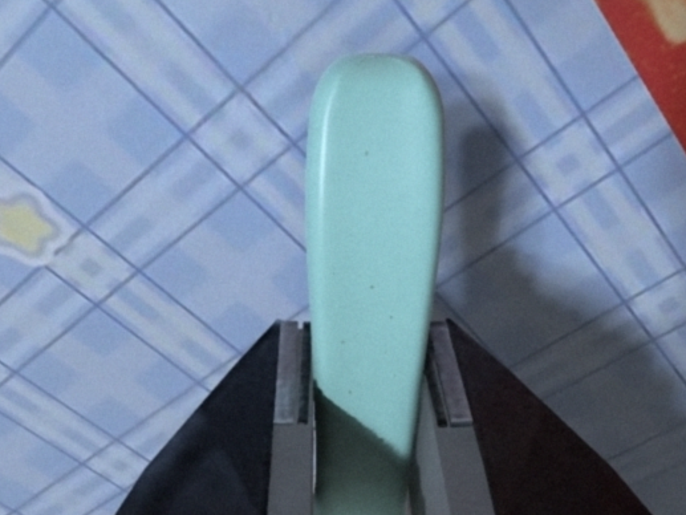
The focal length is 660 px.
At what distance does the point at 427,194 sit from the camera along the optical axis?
0.080 meters

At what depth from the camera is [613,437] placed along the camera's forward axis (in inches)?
7.80

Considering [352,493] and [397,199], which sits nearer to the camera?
[397,199]

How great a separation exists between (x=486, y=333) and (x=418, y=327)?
9.4cm

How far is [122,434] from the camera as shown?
0.628ft

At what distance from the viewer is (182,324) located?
0.170 m

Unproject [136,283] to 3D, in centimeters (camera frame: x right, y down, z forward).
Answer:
(-5.2, 0.6, 16.2)

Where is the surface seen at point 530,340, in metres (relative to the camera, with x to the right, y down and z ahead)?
(0.050, 0.022, 0.177)

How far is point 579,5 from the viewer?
0.131 meters

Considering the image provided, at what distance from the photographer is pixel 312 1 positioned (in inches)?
5.04

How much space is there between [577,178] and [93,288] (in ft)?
0.391

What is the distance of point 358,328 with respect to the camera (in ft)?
0.281

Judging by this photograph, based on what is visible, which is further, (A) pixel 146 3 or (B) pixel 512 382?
(A) pixel 146 3

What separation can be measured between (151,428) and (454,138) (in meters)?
0.120

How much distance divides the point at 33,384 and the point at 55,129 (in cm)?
7.8

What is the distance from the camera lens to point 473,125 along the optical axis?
0.469 feet

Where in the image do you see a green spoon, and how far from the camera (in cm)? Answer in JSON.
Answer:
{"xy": [346, 201], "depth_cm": 8.0}

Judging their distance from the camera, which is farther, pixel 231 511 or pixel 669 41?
pixel 669 41
